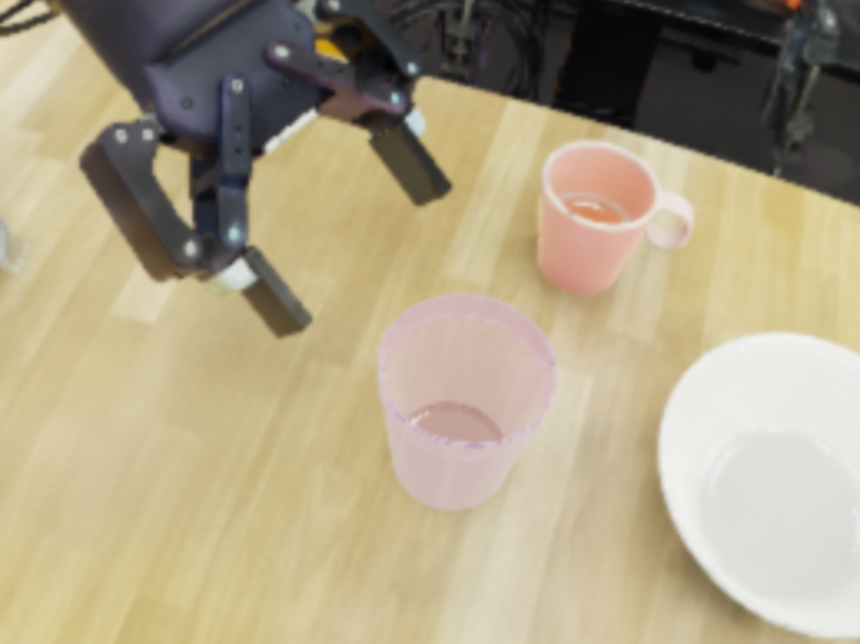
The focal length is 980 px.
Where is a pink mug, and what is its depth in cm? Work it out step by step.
Location: (572, 257)
Edge pixels: (538, 244), (657, 176)
Size in the image = √((657 - 538)² + (244 - 176)²) = 137 px
Real size ≈ 7.3 cm
Depth = focal length · real size / size in the image = 980 · 7.3 / 137 = 52.2 cm
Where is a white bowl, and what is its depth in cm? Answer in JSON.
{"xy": [745, 486], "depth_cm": 46.2}
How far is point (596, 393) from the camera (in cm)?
49.4
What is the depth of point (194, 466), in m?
0.464
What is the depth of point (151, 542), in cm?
44.3
